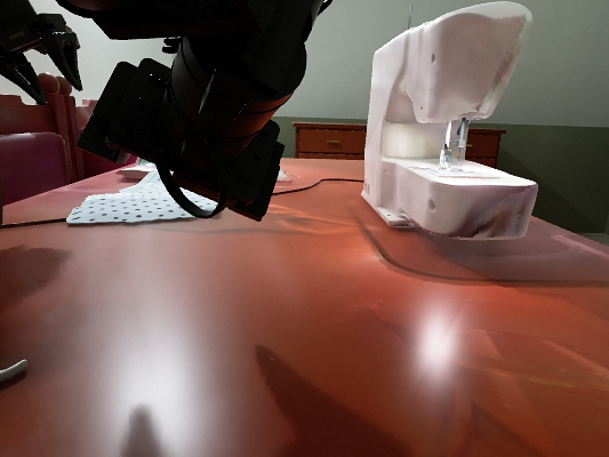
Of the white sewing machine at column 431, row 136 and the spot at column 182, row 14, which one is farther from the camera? white sewing machine at column 431, row 136
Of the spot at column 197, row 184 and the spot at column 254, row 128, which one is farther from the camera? spot at column 197, row 184
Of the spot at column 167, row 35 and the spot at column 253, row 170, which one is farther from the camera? spot at column 253, row 170
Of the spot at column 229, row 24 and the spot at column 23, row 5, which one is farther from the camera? spot at column 23, row 5
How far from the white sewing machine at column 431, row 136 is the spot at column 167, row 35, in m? 0.597
